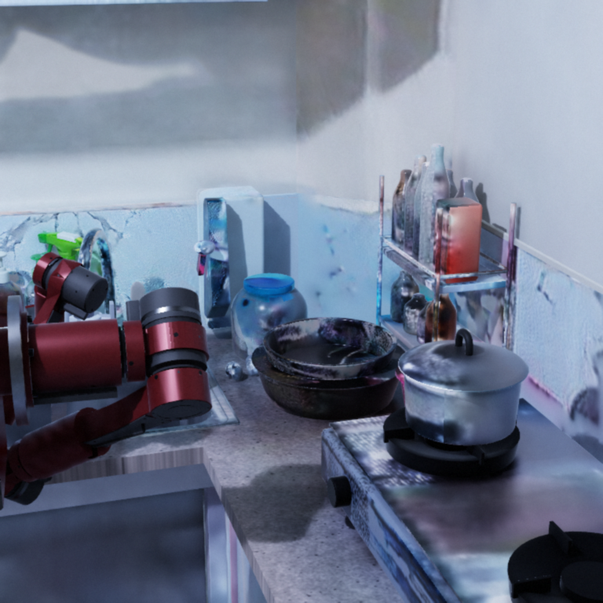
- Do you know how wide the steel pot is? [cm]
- Approximately 18 cm
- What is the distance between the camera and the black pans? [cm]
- Approximately 194 cm
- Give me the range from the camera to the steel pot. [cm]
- Approximately 151 cm
